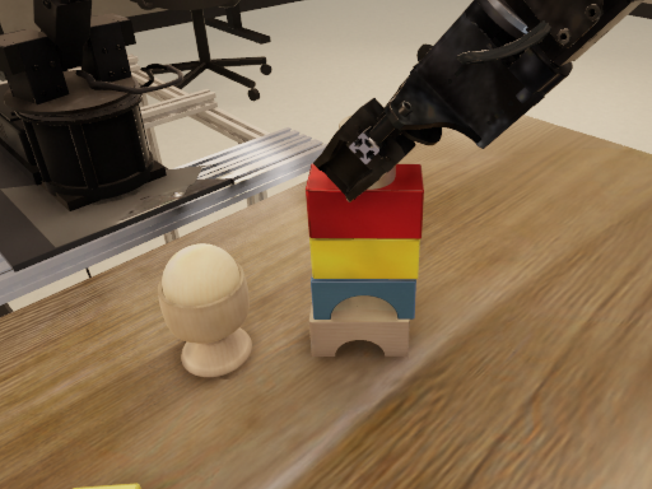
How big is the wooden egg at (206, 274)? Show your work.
Real span ≈ 4.0 cm
Endpoints: (163, 274), (239, 274)
Span in the image = 239 − 163 = 76 px
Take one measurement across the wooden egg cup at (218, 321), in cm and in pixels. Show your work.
Real span ≈ 4.2 cm
Endpoints: (170, 332), (246, 315)
Span in the image = √((246 − 170)² + (332 − 315)²) = 78 px
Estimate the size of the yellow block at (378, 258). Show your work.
Real span ≈ 6.0 cm
Endpoints: (310, 258), (418, 258)
Span in the image = 418 − 310 = 108 px
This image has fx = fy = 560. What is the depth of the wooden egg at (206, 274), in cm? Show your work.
Distance = focal length × real span / span in the image = 560 × 4.0 / 76 = 29.5 cm
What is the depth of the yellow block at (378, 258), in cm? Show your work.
Distance = focal length × real span / span in the image = 560 × 6.0 / 108 = 31.1 cm
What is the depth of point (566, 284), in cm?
41.4
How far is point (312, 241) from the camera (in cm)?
30.7
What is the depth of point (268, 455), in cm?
29.4
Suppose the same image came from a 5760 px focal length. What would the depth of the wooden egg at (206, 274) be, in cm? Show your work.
Distance = focal length × real span / span in the image = 5760 × 4.0 / 76 = 303.2 cm
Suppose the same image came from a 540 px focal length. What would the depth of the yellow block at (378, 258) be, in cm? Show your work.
Distance = focal length × real span / span in the image = 540 × 6.0 / 108 = 30.0 cm
